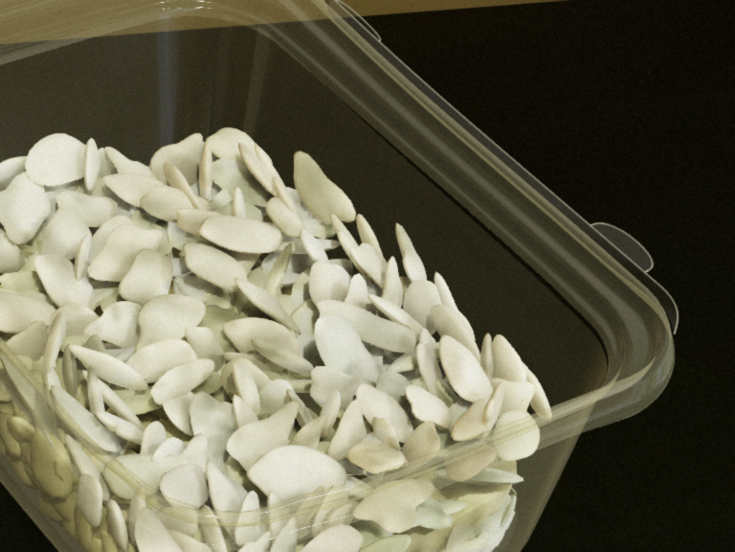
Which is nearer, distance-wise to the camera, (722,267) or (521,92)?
(722,267)

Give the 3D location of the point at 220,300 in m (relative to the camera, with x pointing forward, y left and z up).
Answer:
(0.640, 0.034, -0.006)

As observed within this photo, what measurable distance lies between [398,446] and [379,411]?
0.45 inches

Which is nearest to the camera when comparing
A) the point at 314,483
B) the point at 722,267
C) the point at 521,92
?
the point at 314,483

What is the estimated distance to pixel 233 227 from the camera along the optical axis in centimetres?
64.3

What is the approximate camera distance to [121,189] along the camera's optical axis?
2.170 feet

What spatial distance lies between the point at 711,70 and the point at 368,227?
0.17m

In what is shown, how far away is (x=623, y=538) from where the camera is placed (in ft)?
2.07

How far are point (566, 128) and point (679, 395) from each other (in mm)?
108

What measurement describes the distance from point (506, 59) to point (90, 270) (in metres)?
0.18

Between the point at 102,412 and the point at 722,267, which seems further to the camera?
the point at 722,267

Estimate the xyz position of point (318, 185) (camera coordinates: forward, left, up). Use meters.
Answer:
(0.659, 0.012, 0.022)

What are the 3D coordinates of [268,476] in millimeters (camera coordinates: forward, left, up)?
(584, 21, -42)

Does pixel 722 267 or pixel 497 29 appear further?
pixel 497 29

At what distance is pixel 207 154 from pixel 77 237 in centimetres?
3.7

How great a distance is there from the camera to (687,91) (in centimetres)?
77.0

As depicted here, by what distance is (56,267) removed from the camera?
2.091ft

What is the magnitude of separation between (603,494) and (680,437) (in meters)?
0.03

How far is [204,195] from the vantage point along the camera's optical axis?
2.181 feet

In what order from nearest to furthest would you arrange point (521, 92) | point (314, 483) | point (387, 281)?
point (314, 483)
point (387, 281)
point (521, 92)

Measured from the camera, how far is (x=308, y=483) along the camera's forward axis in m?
0.58

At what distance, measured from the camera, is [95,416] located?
0.60 meters

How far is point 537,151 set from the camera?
74.1 cm
